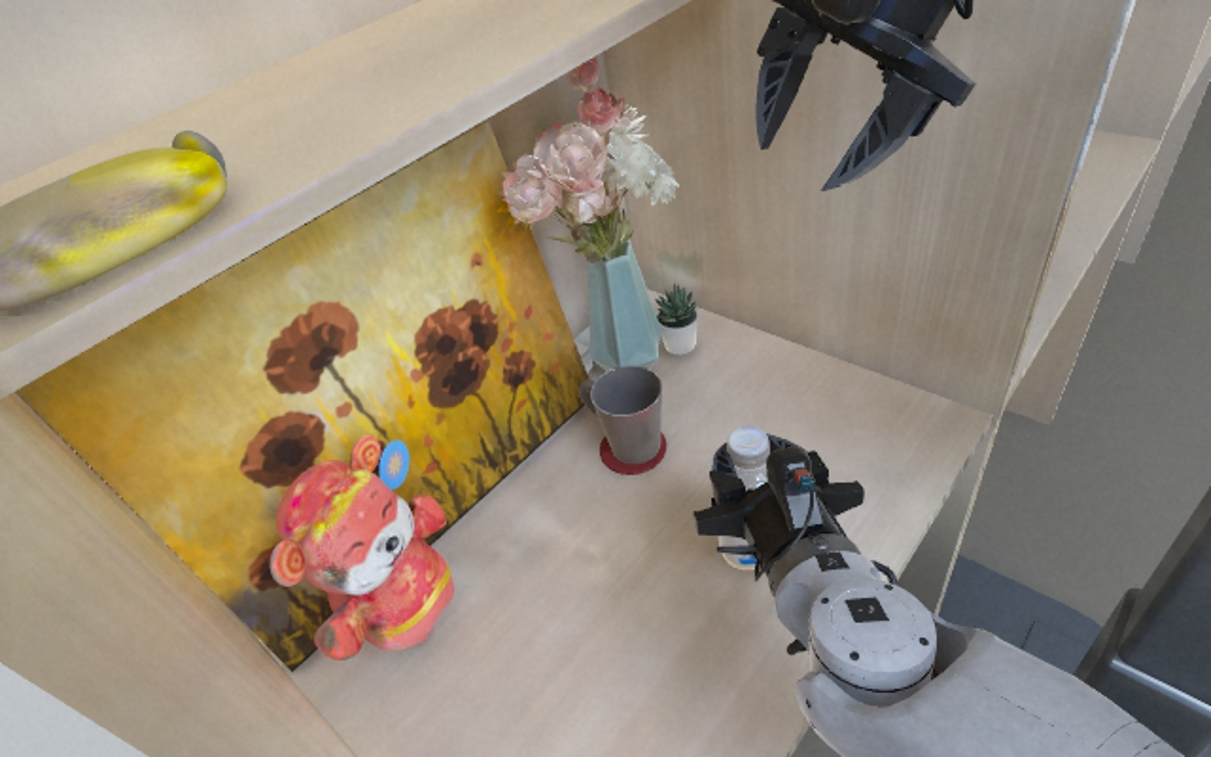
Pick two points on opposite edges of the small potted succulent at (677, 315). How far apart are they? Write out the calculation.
Real size ≈ 10.4 cm
Edge pixels: (674, 283), (681, 353)
Size in the image = √((681 − 674)² + (353 − 283)²) = 70 px
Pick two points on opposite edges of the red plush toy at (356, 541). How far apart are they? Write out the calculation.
Real size ≈ 21.5 cm
Edge pixels: (313, 465), (414, 643)
Size in the image = √((414 − 313)² + (643 − 465)²) = 205 px
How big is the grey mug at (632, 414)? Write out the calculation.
Real size ≈ 12.5 cm
Edge pixels: (610, 369), (654, 456)
Size in the image = √((654 − 610)² + (456 − 369)²) = 97 px
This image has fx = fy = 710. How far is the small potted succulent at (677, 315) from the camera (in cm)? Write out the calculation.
Depth = focal length × real size ÷ size in the image = 710 × 10.4 ÷ 70 = 105.5 cm
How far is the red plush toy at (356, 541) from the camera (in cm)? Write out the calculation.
Depth = focal length × real size ÷ size in the image = 710 × 21.5 ÷ 205 = 74.5 cm
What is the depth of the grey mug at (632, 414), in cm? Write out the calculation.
Depth = focal length × real size ÷ size in the image = 710 × 12.5 ÷ 97 = 91.5 cm
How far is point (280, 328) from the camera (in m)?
0.69
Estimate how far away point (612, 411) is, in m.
0.93
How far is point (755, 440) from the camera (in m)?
0.68
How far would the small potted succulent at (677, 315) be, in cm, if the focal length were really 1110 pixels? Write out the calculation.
Depth = focal length × real size ÷ size in the image = 1110 × 10.4 ÷ 70 = 164.9 cm
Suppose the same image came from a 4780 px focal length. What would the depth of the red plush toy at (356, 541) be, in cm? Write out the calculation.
Depth = focal length × real size ÷ size in the image = 4780 × 21.5 ÷ 205 = 501.3 cm
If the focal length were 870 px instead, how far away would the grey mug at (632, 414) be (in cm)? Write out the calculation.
Depth = focal length × real size ÷ size in the image = 870 × 12.5 ÷ 97 = 112.1 cm
